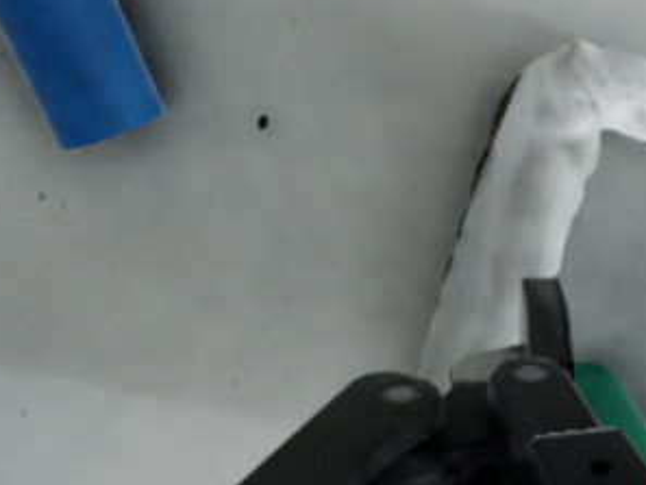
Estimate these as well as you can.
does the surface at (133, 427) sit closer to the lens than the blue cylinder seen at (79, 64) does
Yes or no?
No
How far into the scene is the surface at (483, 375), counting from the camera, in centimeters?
13.2
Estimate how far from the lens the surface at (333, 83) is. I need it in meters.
0.254
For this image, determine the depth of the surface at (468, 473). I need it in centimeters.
11.7
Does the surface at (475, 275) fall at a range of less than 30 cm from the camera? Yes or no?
Yes
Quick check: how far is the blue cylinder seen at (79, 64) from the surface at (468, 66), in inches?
4.1
